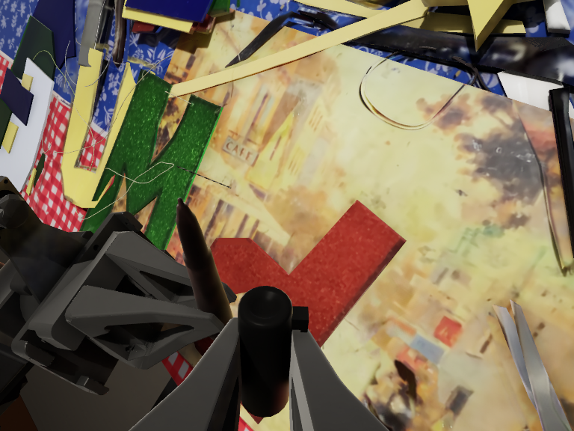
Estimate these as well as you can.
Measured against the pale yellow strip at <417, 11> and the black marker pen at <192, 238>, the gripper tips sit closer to the black marker pen.
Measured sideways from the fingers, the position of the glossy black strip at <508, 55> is 152 millimetres right.
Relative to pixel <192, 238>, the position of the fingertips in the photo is lower.
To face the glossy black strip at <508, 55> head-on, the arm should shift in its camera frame up.
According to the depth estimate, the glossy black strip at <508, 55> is 249 millimetres from the camera.
